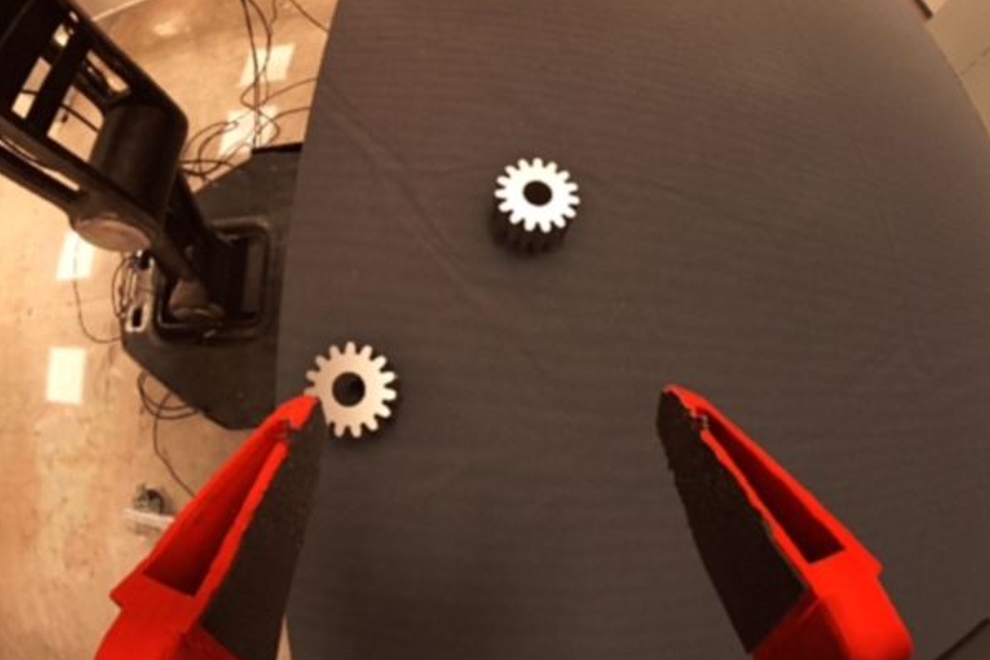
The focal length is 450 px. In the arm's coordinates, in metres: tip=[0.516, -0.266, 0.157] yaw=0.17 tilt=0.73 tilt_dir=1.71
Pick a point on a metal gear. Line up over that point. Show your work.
Metal gear: pixel (364, 368)
Spot straight below the gripper: (476, 417)
Error right in the image ≈ -0.049 m
Error up in the image ≈ 0.021 m
Image right, in the arm's axes = (cos(yaw), sin(yaw)) = (cos(0.17), sin(0.17)) = (0.986, 0.169)
Image up, in the arm's axes = (-sin(yaw), cos(yaw)) = (-0.169, 0.986)
Move = error right × image right + error up × image up = -0.049 × (0.986, 0.169) + 0.021 × (-0.169, 0.986) = (-0.052, 0.012) m
New position = tip + move = (0.516, -0.266) + (-0.052, 0.012) = (0.464, -0.254) m
Distance to move = √((-0.052)² + 0.012²) = 0.053 m
Lined up before the move (within 0.02 m)? 0.053 ≥ 0.02, so no
